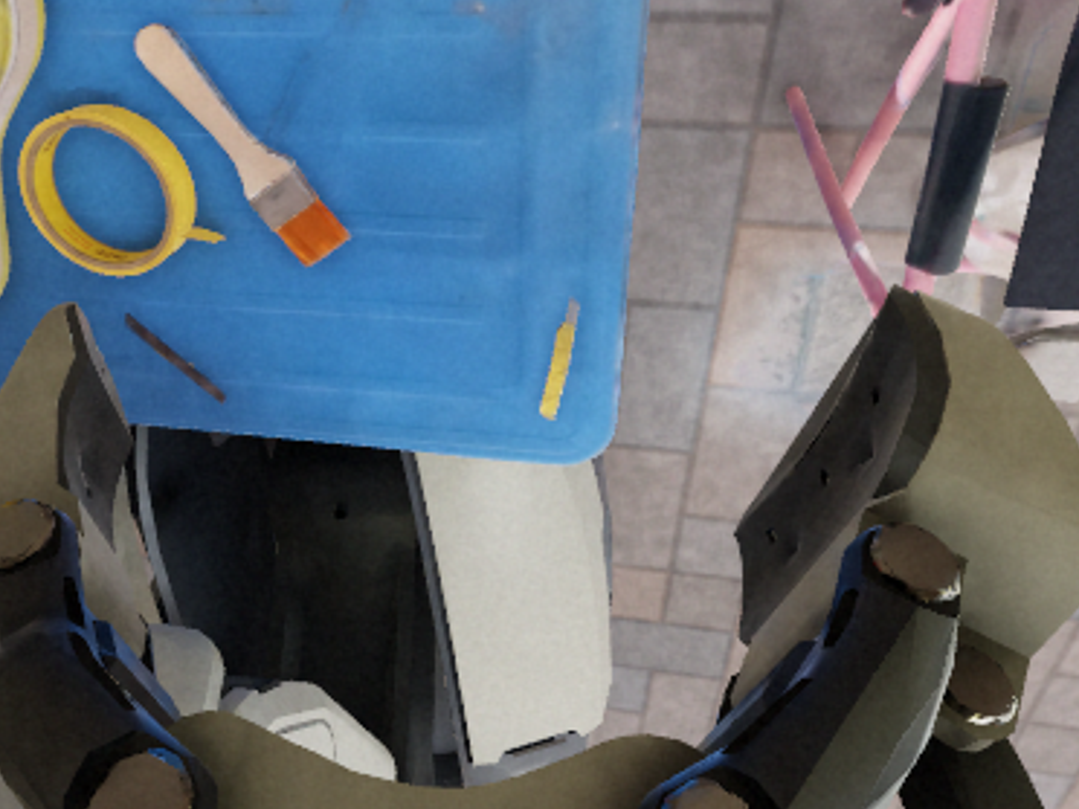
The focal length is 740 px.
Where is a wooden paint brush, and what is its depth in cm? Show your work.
Location: (308, 221)
Endpoints: (150, 23), (327, 255)
Span in the image = √((327 − 150)² + (255 − 23)²) = 292 px
Physical span ≈ 13.8 cm
Distance from the camera = focal length × physical span / span in the image = 740 × 13.8 / 292 = 35.0 cm
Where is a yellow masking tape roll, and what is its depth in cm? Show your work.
Location: (94, 114)
Endpoints: (69, 110), (148, 269)
Span in the image = √((148 − 69)² + (269 − 110)²) = 178 px
Physical span ≈ 8.7 cm
Distance from the camera = focal length × physical span / span in the image = 740 × 8.7 / 178 = 36.2 cm
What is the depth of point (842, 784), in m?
0.056
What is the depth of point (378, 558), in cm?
81.4
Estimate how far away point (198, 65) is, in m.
0.360
